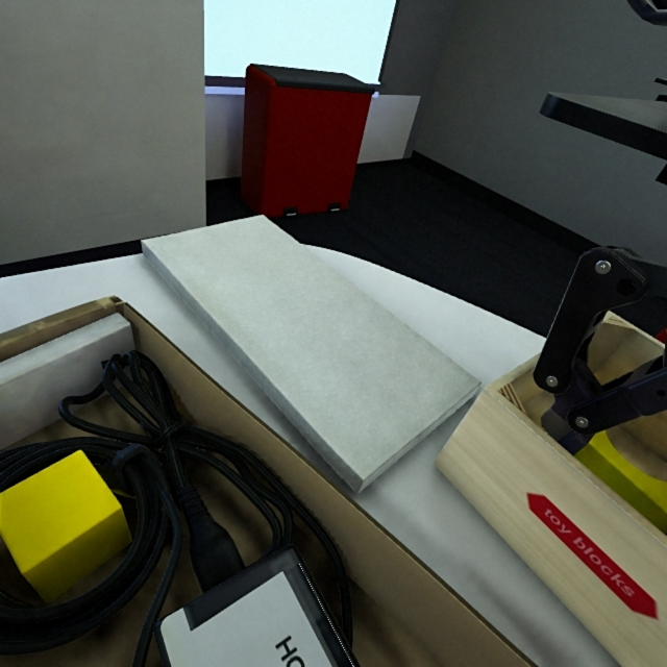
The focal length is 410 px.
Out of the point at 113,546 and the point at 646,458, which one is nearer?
the point at 113,546

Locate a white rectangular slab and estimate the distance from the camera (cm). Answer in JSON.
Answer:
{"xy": [287, 337], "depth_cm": 24.6}

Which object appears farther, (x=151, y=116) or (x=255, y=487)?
(x=151, y=116)

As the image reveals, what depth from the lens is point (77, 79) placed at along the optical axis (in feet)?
3.955

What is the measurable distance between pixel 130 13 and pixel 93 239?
733 millimetres

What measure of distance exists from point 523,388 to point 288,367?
0.413 feet

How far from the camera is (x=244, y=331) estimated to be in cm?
24.2

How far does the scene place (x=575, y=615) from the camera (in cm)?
17.1

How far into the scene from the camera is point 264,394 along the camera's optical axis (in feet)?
0.749

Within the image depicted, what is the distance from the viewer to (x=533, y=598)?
0.174 meters

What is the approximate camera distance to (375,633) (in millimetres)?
152

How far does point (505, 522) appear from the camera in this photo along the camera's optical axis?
0.612 ft

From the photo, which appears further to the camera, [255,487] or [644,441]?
[644,441]

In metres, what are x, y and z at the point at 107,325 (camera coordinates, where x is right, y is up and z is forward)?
(-0.105, 0.004, 0.189)

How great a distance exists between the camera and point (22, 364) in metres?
0.166

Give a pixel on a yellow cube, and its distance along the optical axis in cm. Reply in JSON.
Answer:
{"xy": [71, 540], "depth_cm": 13.0}

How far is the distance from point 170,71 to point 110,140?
0.300m

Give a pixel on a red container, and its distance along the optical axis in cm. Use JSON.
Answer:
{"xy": [298, 148], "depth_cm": 180.0}

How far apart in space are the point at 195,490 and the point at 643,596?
169 mm

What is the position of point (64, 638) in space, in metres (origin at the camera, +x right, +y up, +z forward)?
(-0.082, -0.092, 0.123)
